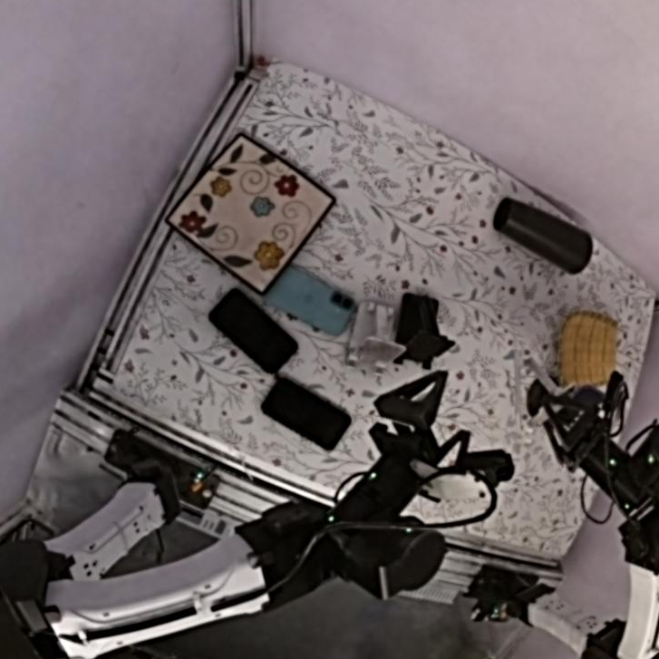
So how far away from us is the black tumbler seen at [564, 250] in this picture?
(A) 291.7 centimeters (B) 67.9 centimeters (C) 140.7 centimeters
(B) 67.9 centimeters
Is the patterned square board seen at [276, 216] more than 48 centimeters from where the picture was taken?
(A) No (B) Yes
(B) Yes
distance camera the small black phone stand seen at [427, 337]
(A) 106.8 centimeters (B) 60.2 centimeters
(B) 60.2 centimeters
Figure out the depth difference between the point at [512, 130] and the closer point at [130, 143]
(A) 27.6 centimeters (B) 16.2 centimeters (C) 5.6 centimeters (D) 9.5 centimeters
(B) 16.2 centimeters
